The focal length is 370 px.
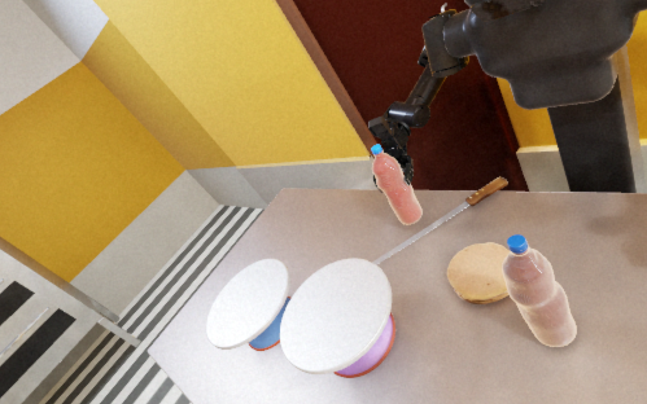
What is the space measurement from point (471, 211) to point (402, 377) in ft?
1.659

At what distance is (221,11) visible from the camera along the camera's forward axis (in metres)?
2.018

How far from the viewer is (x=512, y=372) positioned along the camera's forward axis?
720 millimetres

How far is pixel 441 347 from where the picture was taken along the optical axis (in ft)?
2.732

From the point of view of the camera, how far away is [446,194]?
118.3cm

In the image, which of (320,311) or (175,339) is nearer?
(320,311)

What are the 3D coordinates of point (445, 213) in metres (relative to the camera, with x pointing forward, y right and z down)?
(1.128, 0.371, 0.034)

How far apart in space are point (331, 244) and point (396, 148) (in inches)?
16.83

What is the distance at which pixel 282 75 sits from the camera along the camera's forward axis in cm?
214.2

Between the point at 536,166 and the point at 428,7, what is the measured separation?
0.809 m

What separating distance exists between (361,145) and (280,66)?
0.649m

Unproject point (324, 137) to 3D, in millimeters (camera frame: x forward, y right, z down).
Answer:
(2369, 8, -412)

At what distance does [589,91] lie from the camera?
0.769 metres

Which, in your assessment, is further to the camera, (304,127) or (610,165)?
(304,127)

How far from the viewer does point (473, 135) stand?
1.751 meters

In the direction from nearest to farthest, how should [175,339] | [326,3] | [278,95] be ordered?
[175,339] < [326,3] < [278,95]

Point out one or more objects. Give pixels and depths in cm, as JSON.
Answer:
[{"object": "white blue turntable", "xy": [258, 293], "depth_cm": 111.8}, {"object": "bread knife", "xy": [479, 194], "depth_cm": 108.4}, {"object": "white purple turntable", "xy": [336, 295], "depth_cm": 93.3}, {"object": "brown syrup bottle", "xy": [532, 280], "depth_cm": 59.3}]

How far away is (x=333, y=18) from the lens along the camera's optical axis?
1695 mm
